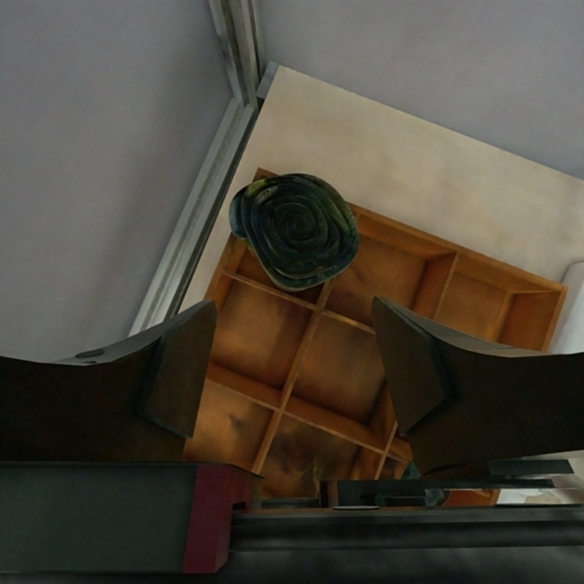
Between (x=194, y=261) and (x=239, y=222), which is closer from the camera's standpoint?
(x=239, y=222)

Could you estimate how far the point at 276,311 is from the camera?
0.26 m

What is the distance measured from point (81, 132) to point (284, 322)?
196 mm

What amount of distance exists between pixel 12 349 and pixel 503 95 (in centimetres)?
41.6

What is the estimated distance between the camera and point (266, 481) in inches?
9.72

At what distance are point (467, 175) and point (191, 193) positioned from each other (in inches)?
11.35

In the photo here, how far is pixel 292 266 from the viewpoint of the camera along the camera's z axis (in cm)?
19.1

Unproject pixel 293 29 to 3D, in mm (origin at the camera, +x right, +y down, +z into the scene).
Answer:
(1, -234, 244)

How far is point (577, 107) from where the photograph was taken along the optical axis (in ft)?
0.71

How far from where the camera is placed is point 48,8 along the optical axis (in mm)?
130

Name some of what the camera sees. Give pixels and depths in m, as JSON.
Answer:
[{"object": "dark green cloth roll", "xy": [291, 232], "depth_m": 0.191}]

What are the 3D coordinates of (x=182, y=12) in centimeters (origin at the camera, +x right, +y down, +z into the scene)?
(-8.3, -21.2, 20.8)

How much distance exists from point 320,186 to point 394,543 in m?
0.20

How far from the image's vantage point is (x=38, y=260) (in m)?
0.17

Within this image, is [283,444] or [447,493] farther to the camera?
[283,444]

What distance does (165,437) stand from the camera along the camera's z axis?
100 mm

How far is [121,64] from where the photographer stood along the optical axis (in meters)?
0.18

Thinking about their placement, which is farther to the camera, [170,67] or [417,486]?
[170,67]
